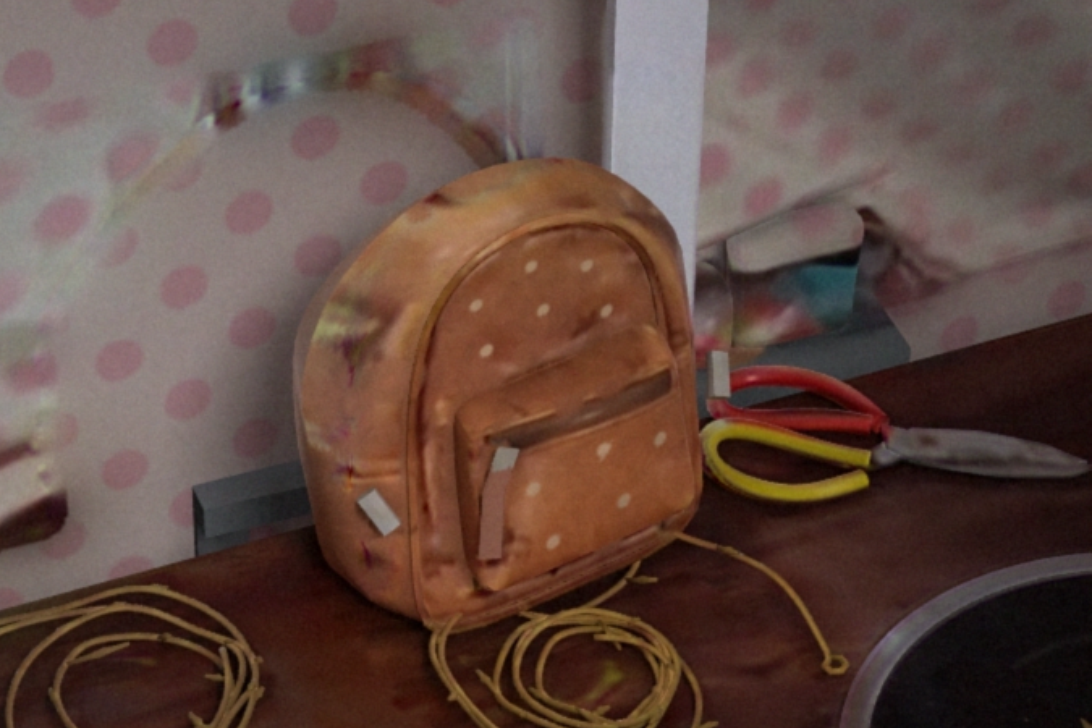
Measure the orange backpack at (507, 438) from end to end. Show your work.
Real span ≈ 22.0 cm
Opposite edges: (456, 179), (541, 603)
Span in pixels = √((541 − 456)² + (603 − 179)²) = 432 px
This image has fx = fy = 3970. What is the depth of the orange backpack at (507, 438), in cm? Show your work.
Depth = focal length × real span / span in pixels = 3970 × 22.0 / 432 = 202.2 cm
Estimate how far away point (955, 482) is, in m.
2.058
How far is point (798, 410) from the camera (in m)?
2.088
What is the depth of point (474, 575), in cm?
194.6
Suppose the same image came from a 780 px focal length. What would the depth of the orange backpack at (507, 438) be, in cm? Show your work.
Depth = focal length × real span / span in pixels = 780 × 22.0 / 432 = 39.7 cm
